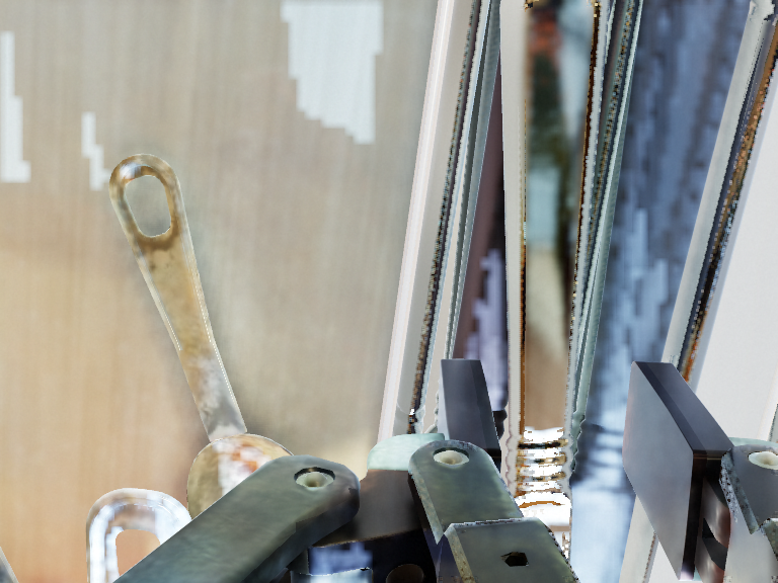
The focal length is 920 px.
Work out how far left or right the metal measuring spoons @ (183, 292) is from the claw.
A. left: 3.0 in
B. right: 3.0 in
A

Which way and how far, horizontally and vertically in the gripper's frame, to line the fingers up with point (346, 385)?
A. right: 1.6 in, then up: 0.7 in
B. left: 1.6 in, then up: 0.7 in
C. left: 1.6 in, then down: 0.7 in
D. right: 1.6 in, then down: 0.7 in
C

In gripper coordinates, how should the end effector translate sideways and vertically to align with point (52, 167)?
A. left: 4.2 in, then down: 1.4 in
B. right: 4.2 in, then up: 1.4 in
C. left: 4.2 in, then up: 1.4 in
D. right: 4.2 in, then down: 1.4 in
C

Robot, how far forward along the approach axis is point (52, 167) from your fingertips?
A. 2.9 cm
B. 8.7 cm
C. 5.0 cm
C

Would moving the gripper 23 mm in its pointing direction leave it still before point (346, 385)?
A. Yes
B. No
A

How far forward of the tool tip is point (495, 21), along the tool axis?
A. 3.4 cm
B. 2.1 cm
A

